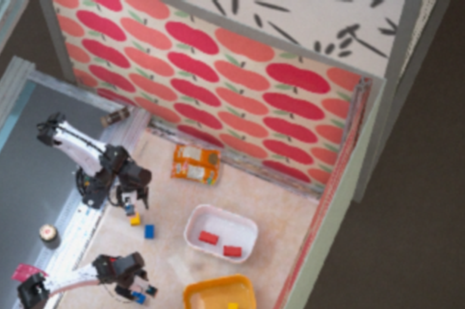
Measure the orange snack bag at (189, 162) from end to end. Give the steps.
Real size ≈ 16.8 cm
Endpoints: (173, 160), (219, 168)
Size in pixels = √((219 - 173)² + (168 - 160)²) = 47 px
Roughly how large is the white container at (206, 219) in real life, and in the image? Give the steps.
Real size ≈ 24.7 cm
Endpoints: (188, 221), (254, 245)
Size in pixels = √((254 - 188)² + (245 - 221)²) = 70 px
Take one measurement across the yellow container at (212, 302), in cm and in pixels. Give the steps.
Real size ≈ 25.0 cm
Endpoints: (184, 308), (254, 294)
Size in pixels = √((254 - 184)² + (308 - 294)²) = 71 px
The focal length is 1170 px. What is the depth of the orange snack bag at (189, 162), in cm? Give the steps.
Depth = focal length × real size / size in pixels = 1170 × 16.8 / 47 = 418.2 cm
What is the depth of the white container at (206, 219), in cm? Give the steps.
Depth = focal length × real size / size in pixels = 1170 × 24.7 / 70 = 412.8 cm
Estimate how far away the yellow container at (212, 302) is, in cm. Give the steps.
Depth = focal length × real size / size in pixels = 1170 × 25.0 / 71 = 412.0 cm
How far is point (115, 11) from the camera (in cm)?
362.1
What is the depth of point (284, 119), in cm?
379.0
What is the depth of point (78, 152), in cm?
399.8
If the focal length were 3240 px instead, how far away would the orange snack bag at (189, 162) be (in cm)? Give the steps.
Depth = focal length × real size / size in pixels = 3240 × 16.8 / 47 = 1158.1 cm
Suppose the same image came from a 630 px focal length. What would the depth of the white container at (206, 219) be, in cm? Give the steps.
Depth = focal length × real size / size in pixels = 630 × 24.7 / 70 = 222.3 cm
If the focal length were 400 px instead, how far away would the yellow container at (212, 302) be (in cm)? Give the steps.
Depth = focal length × real size / size in pixels = 400 × 25.0 / 71 = 140.8 cm
